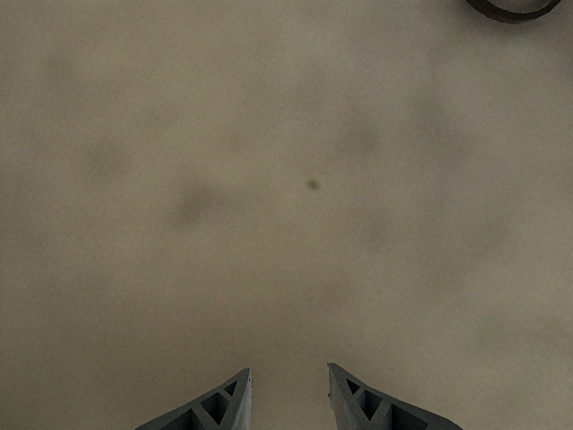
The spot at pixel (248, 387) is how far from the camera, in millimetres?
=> 108 millimeters
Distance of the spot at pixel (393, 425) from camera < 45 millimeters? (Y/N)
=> N
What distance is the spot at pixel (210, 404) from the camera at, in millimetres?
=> 98 millimeters
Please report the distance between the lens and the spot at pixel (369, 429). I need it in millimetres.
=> 80 millimeters
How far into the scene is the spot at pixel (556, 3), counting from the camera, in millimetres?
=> 136 millimeters
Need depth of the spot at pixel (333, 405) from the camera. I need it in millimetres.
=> 111 millimeters
